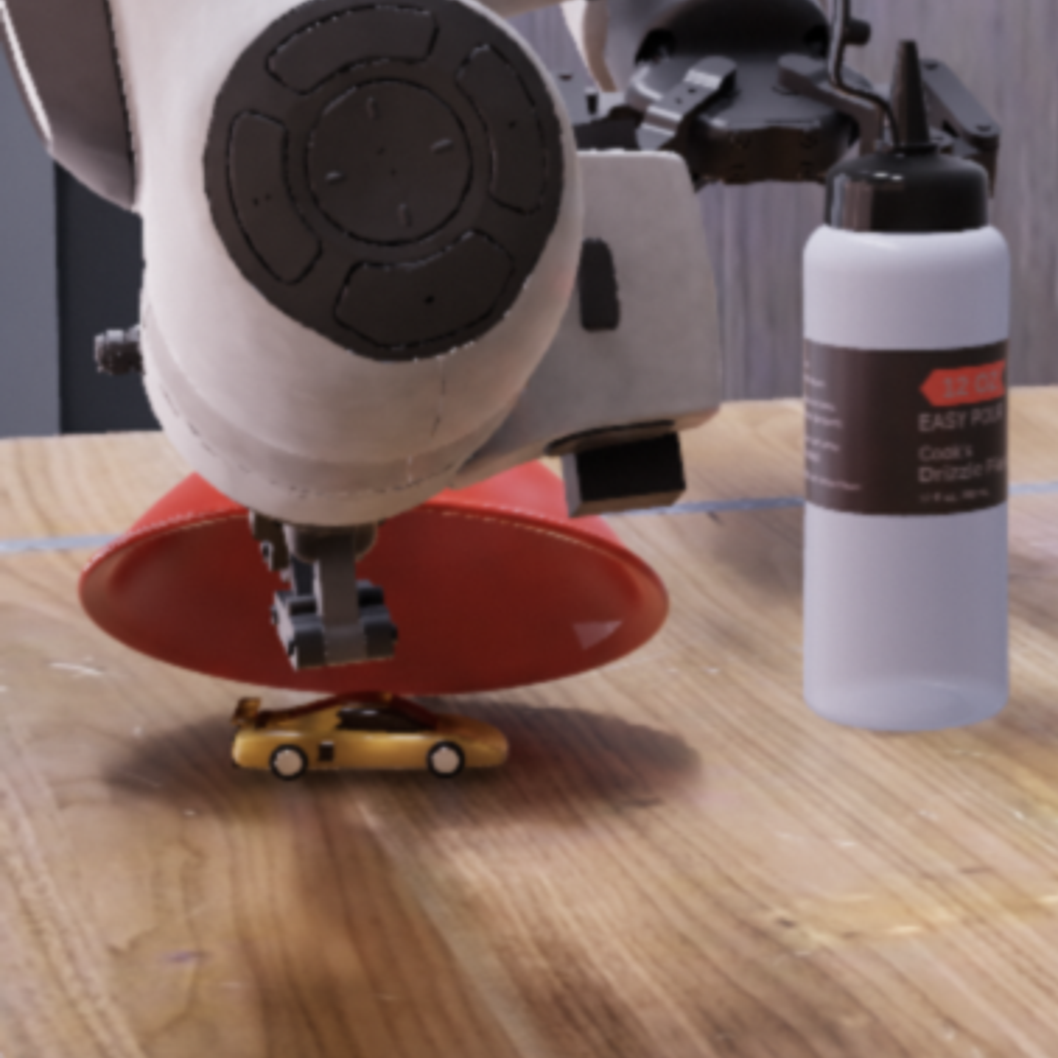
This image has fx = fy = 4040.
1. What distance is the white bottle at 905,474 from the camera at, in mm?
1157mm.
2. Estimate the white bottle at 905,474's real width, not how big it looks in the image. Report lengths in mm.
59mm.
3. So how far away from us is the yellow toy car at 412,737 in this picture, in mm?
1119mm.
